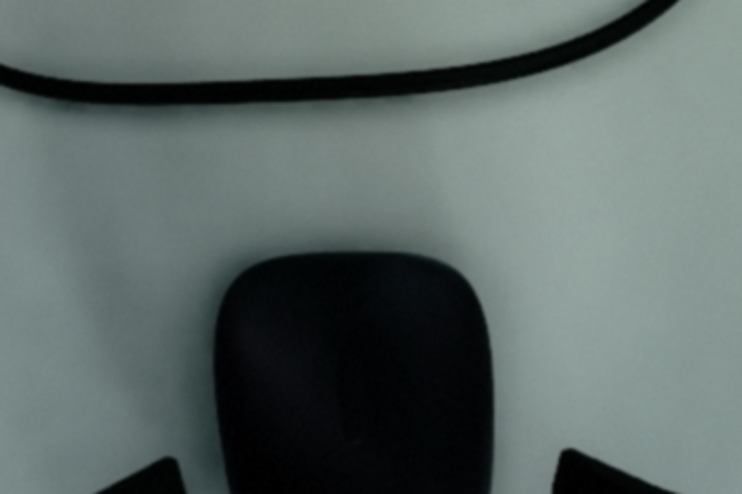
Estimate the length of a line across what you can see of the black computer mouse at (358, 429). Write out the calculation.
Actual span ~ 6.3 cm
Endpoints: (218, 429), (493, 429)
Span in pixels = 493 - 218 = 275 px
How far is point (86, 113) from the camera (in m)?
0.11
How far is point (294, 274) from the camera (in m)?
0.10
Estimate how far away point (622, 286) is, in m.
0.12
